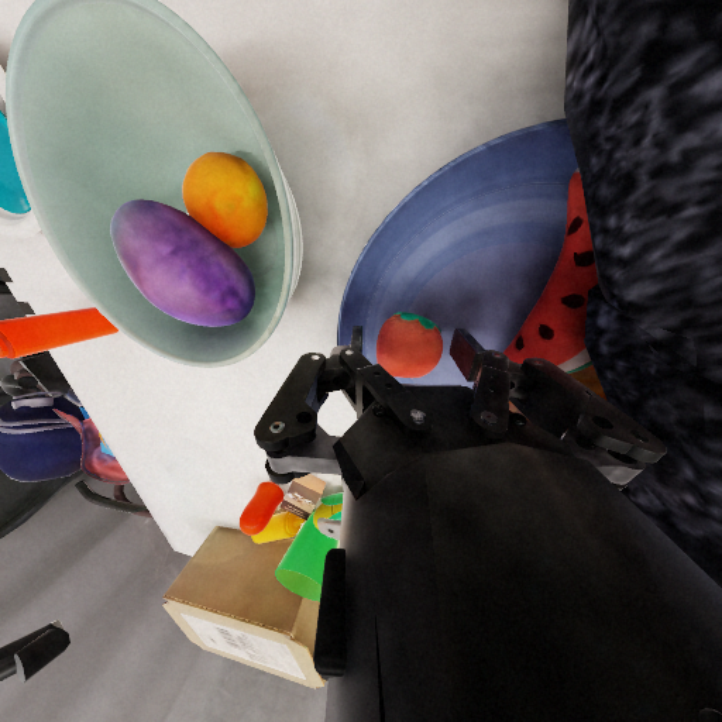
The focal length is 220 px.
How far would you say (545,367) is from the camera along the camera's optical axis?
11.3cm

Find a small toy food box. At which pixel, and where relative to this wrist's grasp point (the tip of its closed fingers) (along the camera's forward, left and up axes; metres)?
[310, 487], offset (0.132, 0.103, -0.193)

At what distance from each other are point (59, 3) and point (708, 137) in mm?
243

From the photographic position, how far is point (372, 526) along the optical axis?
4.7cm

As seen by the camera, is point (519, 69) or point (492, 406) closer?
point (492, 406)

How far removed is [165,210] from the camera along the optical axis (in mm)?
132

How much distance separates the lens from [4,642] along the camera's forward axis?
63.3 centimetres

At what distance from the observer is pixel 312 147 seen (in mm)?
163

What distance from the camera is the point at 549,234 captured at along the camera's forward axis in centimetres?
15.0

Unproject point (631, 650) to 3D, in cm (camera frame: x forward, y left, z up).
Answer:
(2.4, -2.9, -3.1)

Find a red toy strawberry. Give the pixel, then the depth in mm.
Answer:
(398, 340), 152 mm

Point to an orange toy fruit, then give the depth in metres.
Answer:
[227, 213], 0.142 metres

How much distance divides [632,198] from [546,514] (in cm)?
11.9

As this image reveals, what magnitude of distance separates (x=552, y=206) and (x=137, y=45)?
232mm

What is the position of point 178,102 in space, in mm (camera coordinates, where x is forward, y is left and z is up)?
(128, 104, 147)

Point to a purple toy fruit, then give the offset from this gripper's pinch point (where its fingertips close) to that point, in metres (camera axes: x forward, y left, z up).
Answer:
(206, 284), offset (-0.033, 0.132, 0.027)

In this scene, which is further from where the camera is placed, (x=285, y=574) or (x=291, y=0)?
(x=285, y=574)

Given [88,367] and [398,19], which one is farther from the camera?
[88,367]

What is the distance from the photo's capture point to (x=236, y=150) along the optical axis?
152 mm

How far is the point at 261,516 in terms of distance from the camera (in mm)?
310

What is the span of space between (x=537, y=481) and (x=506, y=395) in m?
0.06
